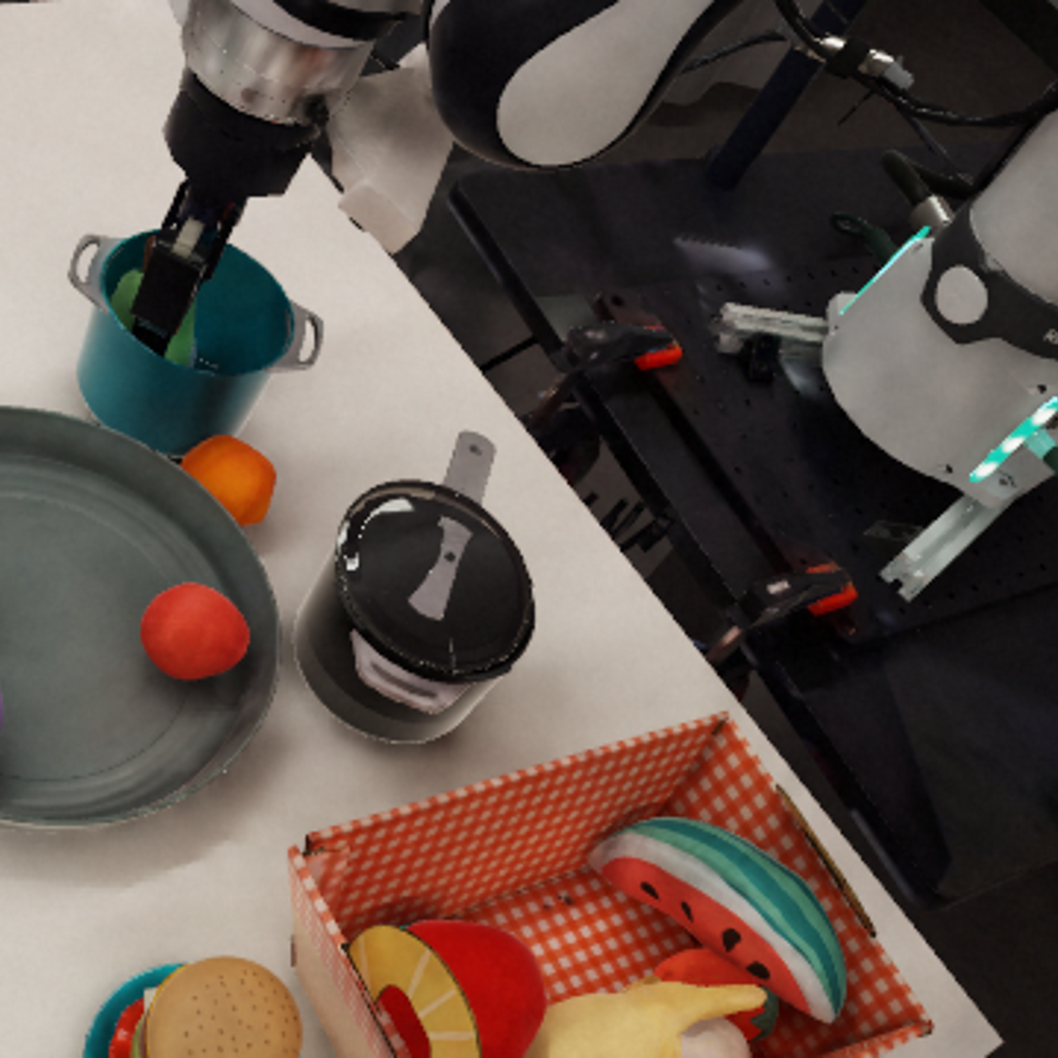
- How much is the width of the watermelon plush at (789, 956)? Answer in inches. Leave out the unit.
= 2.2
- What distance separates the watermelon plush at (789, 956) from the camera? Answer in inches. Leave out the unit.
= 30.0
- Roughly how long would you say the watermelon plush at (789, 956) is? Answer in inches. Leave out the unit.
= 4.9
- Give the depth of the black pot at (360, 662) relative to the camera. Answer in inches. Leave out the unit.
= 31.7
